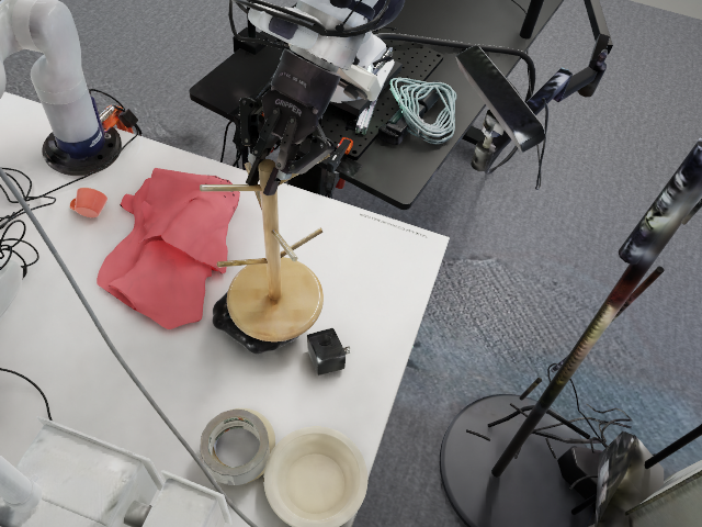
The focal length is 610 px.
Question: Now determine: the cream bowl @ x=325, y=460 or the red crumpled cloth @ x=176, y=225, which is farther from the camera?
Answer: The red crumpled cloth

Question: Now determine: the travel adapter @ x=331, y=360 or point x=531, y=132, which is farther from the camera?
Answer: The travel adapter @ x=331, y=360

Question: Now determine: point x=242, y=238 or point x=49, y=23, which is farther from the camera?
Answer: Point x=242, y=238

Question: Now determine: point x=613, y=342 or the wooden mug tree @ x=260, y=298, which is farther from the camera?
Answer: Point x=613, y=342

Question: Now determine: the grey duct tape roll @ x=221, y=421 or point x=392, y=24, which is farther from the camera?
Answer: Point x=392, y=24

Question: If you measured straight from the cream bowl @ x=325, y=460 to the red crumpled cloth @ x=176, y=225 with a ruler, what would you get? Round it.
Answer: 51 cm

